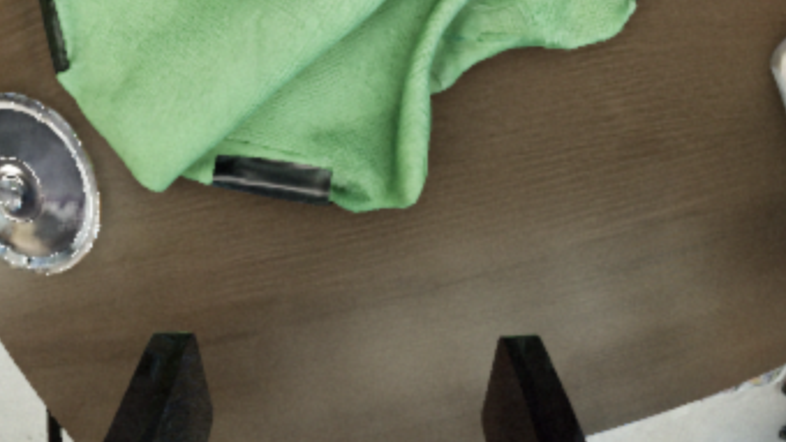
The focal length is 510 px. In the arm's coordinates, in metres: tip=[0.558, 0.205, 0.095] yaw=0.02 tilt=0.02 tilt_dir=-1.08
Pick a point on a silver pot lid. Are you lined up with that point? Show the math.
Silver pot lid: pixel (1, 151)
Spot straight below the gripper: (346, 138)
Offset right in the image ≈ -0.165 m
Offset up in the image ≈ 0.000 m
Image right, in the arm's axes = (cos(yaw), sin(yaw)) = (cos(0.02), sin(0.02)) = (1.000, 0.020)
Image up, in the arm's axes = (-sin(yaw), cos(yaw)) = (-0.020, 1.000)
Move = offset right × image right + offset up × image up = -0.165 × (1.000, 0.020) + 0.000 × (-0.020, 1.000) = (-0.165, -0.003) m
Target = tip + move = (0.558, 0.205) + (-0.165, -0.003) = (0.393, 0.202) m
Length of the move = √((-0.165)² + (-0.003)²) = 0.165 m
Lined up (within 0.02 m)? 0.165 ≥ 0.02, so no
